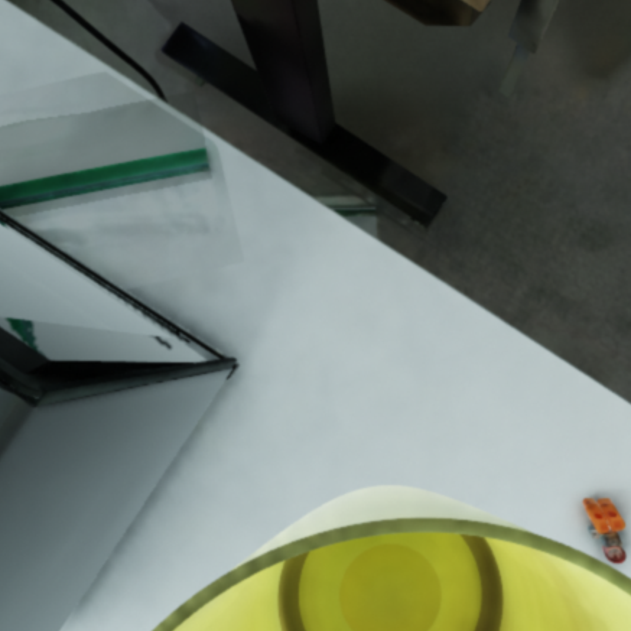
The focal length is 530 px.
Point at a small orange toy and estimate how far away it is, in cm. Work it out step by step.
Pixel: (607, 514)
Opposite edges: (601, 498), (612, 563)
Size in the image = sqrt((612 - 601)**2 + (563 - 498)**2) = 66 px
Physical size ~ 4.1 cm
Distance from the camera = focal length * physical size / size in the image = 530 * 4.1 / 66 = 32.9 cm
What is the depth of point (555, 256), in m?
1.114
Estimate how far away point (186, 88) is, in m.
1.124
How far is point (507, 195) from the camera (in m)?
1.119
